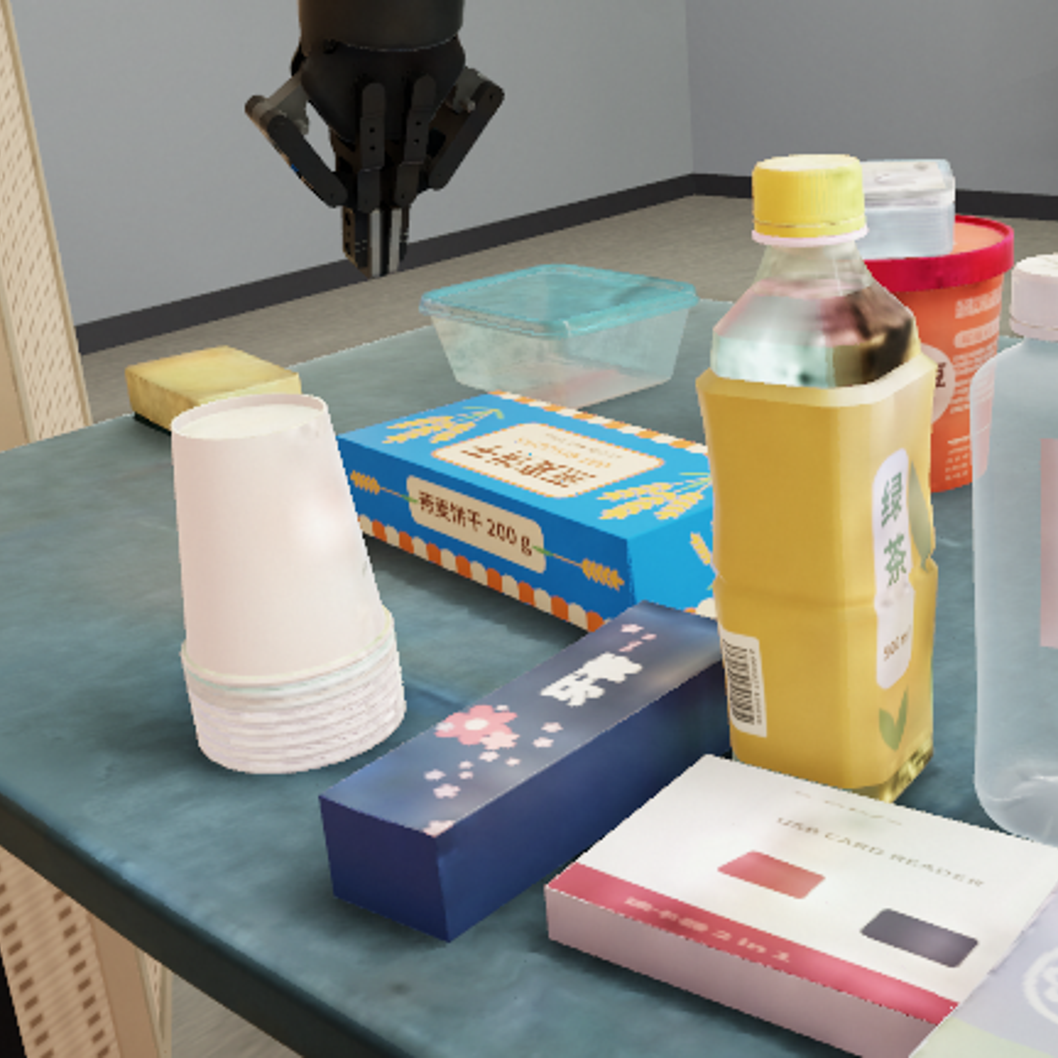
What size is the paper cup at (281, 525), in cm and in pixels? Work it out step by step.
Physical size: about 10.4 cm
Opposite edges: (276, 394), (289, 682)
Apparent size = sqrt((289 - 276)^2 + (682 - 394)^2) = 288 px
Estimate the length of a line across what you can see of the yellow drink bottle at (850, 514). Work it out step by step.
Physical size: about 6.8 cm
Opposite edges: (712, 514), (932, 514)
Apparent size = 932 - 712 = 220 px
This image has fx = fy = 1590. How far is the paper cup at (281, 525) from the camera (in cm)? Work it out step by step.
Distance = focal length * physical size / apparent size = 1590 * 10.4 / 288 = 57.4 cm
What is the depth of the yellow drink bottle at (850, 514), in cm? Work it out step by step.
Distance = focal length * physical size / apparent size = 1590 * 6.8 / 220 = 49.1 cm
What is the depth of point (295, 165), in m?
0.731
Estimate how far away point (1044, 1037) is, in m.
0.328
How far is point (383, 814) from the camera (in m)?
0.451
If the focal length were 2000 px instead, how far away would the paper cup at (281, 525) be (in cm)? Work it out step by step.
Distance = focal length * physical size / apparent size = 2000 * 10.4 / 288 = 72.2 cm
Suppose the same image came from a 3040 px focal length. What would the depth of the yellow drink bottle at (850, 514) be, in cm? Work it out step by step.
Distance = focal length * physical size / apparent size = 3040 * 6.8 / 220 = 94.0 cm
